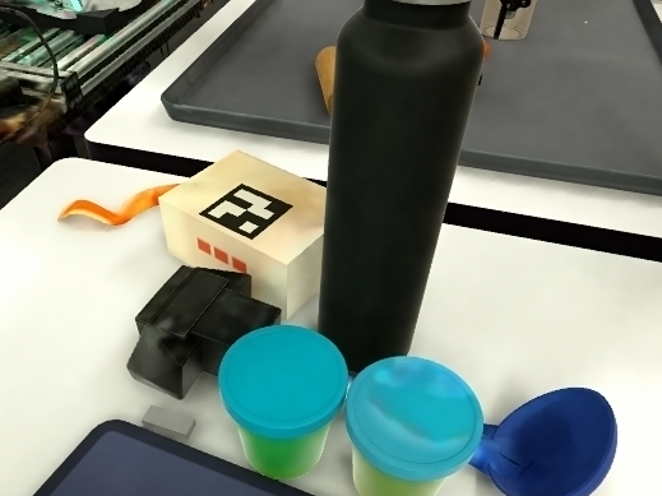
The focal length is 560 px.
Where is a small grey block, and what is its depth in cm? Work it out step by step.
Position in the image: (185, 430)
Opposite edges: (145, 414), (192, 430)
Apparent span = sqrt((192 - 145)**2 + (430 - 414)**2) = 50 px
Physical span ~ 3.3 cm
Depth = focal length * physical span / apparent span = 560 * 3.3 / 50 = 37.0 cm
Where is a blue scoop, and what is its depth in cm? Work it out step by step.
Position in the image: (544, 459)
Opposite edges: (493, 481), (616, 420)
Apparent span = sqrt((616 - 493)**2 + (481 - 420)**2) = 137 px
Physical span ~ 7.8 cm
Depth = focal length * physical span / apparent span = 560 * 7.8 / 137 = 31.9 cm
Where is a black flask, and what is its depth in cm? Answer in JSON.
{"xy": [411, 54], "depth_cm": 24.2}
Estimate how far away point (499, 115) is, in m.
0.663
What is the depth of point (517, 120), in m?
0.656
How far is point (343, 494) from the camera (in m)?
0.340
